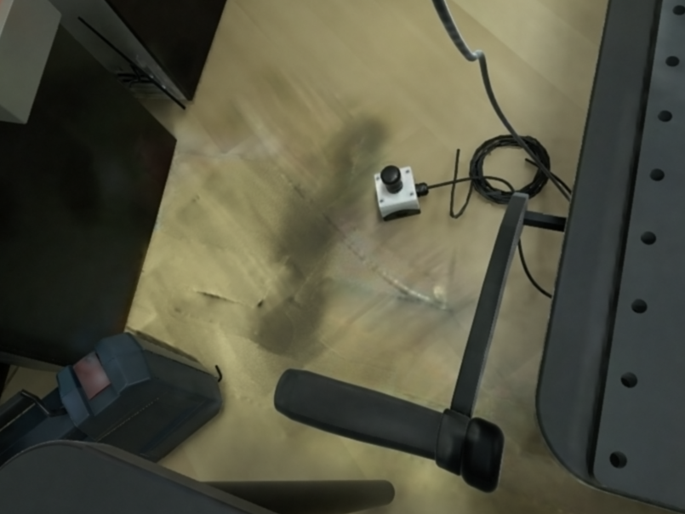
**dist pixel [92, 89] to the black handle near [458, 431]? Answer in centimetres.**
The direct distance between pixel [92, 89] and the black handle near [458, 431] works out to 101.6 centimeters.

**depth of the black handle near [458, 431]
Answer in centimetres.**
In camera coordinates, the black handle near [458, 431] has a depth of 22.1 centimeters.

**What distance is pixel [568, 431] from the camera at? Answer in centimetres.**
The z-distance from the camera to pixel [568, 431] is 23.0 centimeters.

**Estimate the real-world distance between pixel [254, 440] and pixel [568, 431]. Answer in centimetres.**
A straight line from pixel [254, 440] to pixel [568, 431] would be 85.6 centimeters long.

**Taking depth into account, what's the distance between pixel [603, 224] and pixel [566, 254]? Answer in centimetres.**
As the crow flies, pixel [603, 224] to pixel [566, 254] is 2.2 centimeters.

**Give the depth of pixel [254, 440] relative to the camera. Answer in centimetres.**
Relative to the camera, pixel [254, 440] sits at a depth of 101.3 centimeters.

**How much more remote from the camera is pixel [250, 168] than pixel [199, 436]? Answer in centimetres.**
The difference in camera distance, pixel [250, 168] minus pixel [199, 436], is 17.7 centimeters.

